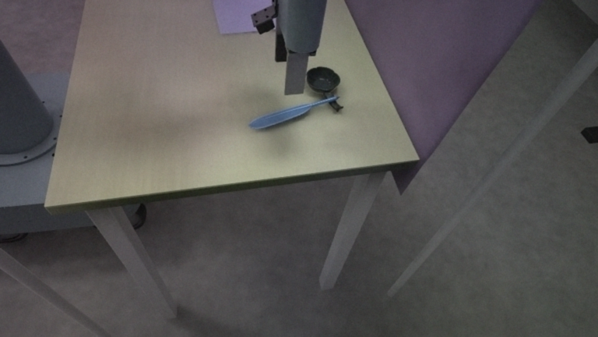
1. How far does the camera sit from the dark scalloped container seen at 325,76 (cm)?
76 cm
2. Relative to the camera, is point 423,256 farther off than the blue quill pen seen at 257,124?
yes
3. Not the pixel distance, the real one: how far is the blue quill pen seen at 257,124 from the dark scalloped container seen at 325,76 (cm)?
18 cm
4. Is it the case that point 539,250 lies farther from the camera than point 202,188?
yes
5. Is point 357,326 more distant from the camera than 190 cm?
no
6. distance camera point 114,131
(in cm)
65 cm
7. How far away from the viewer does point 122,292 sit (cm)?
121 cm
